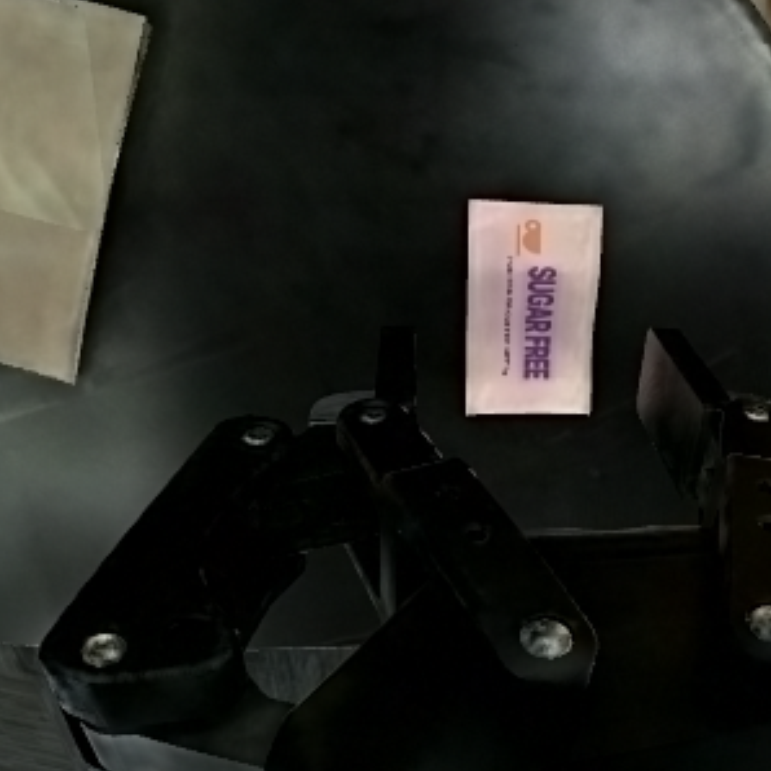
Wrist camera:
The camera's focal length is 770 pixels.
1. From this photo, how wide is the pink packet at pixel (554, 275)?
3.4 centimeters
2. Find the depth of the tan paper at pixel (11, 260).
19.4 centimeters
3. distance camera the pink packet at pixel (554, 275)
19.8 centimeters
